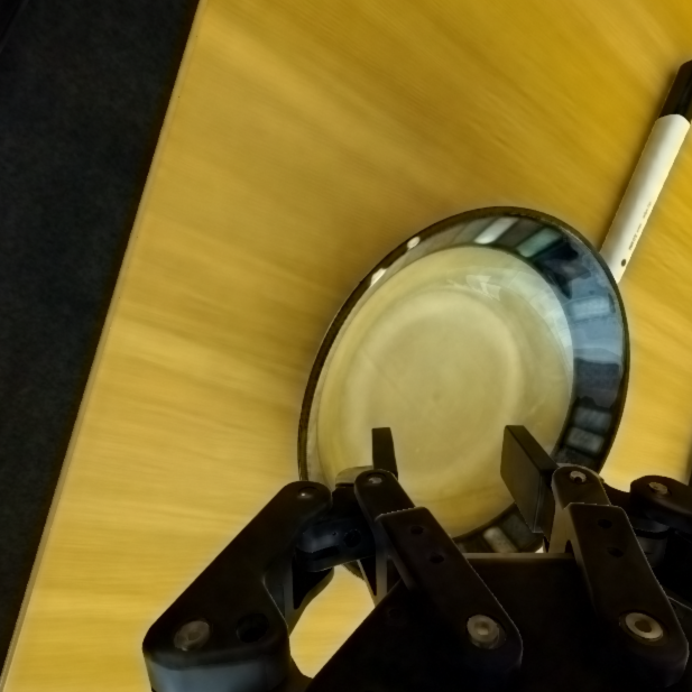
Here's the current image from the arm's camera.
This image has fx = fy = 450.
Input: How do I reposition the tool tip sideways and up or down so it's aimed at the spot at column 39, row 648?
Output: 19.2 cm left, 11.7 cm down
Input: How do I reposition the tool tip sideways and up or down so it's aimed at the white marker at column 628, row 214?
Output: 14.3 cm right, 9.1 cm up
Input: How do I reposition the tool tip sideways and up or down so it's aimed at the spot at column 626, row 25?
Output: 12.8 cm right, 19.7 cm up
